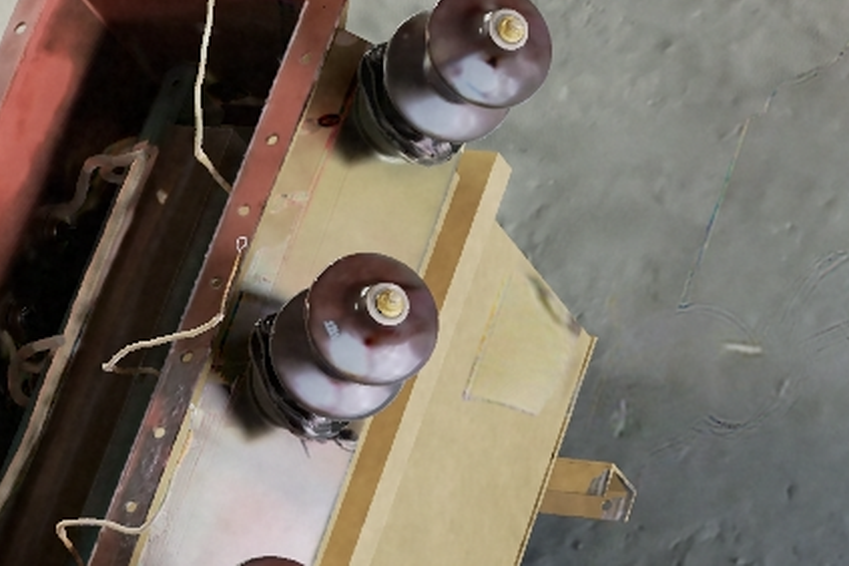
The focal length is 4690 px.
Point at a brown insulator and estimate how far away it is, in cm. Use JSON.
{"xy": [344, 380], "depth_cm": 454.2}
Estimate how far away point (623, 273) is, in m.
5.454
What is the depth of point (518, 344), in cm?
518.7
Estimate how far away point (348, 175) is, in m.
4.783
